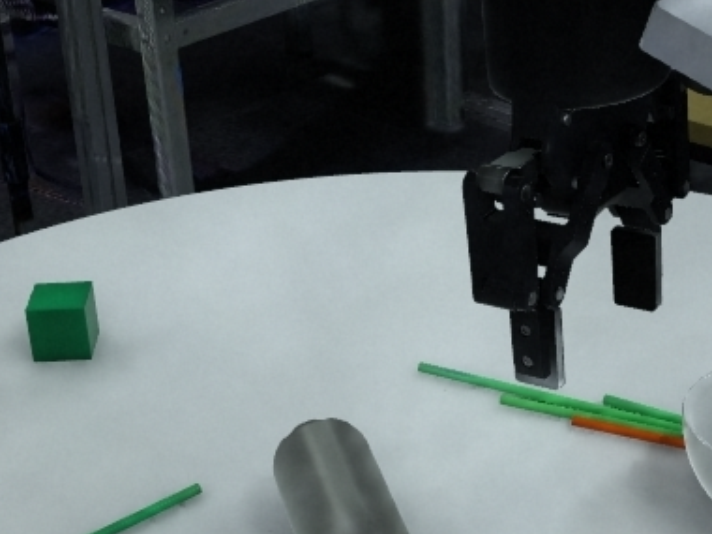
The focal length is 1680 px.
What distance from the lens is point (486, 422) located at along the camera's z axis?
128.0cm

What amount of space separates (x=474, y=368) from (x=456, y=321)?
81mm

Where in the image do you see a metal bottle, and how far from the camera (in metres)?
(330, 529), 1.056 metres

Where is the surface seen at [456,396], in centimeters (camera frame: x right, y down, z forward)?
(7.8, 10.1, 131.7)

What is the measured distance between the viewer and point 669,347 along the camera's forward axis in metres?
1.366

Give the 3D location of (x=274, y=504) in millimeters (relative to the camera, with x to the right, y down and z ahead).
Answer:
(-58, 169, 1198)

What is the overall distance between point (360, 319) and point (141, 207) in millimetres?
337

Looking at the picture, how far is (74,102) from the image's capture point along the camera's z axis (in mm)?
2339

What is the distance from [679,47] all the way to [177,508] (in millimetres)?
705

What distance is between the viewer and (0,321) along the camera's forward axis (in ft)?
4.834

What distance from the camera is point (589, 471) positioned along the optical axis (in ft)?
3.981

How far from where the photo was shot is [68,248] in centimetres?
159.9

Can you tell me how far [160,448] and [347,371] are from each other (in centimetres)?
17.4

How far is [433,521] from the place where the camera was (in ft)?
3.833

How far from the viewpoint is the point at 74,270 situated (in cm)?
155.5
